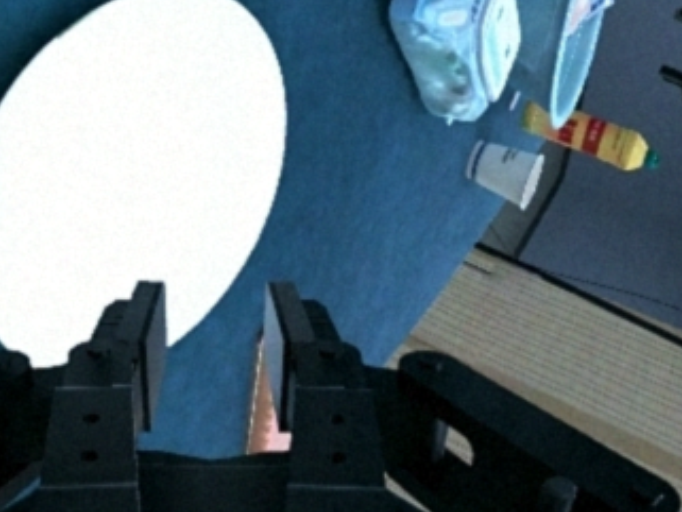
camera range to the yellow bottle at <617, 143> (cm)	90
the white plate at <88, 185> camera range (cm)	27
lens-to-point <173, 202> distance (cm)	33
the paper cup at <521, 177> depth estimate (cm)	75
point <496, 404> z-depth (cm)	10
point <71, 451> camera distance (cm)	7
